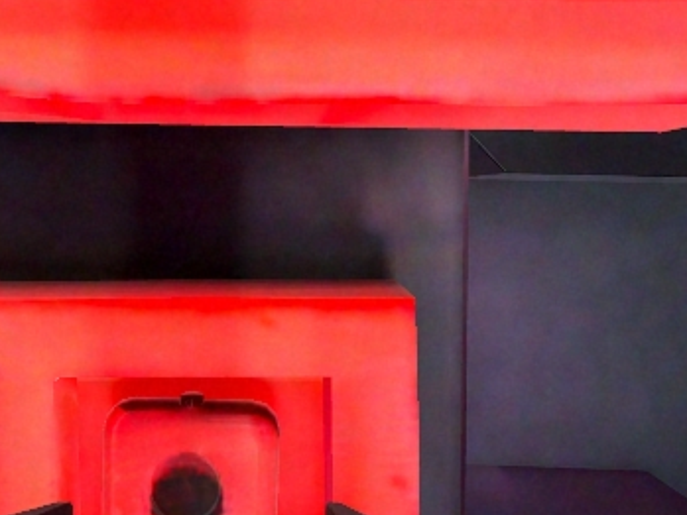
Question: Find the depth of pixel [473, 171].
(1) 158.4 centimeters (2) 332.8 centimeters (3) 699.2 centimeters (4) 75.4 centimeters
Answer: (4) 75.4 centimeters

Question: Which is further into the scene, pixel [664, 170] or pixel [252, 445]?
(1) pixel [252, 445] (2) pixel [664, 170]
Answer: (2) pixel [664, 170]

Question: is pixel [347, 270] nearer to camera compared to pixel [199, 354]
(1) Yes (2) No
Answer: (2) No

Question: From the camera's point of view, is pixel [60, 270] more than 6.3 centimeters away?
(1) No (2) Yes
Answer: (2) Yes

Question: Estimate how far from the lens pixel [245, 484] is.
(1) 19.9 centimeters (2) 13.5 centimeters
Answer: (2) 13.5 centimeters

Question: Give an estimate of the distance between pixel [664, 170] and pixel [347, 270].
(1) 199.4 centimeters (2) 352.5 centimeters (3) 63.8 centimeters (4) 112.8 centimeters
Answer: (3) 63.8 centimeters

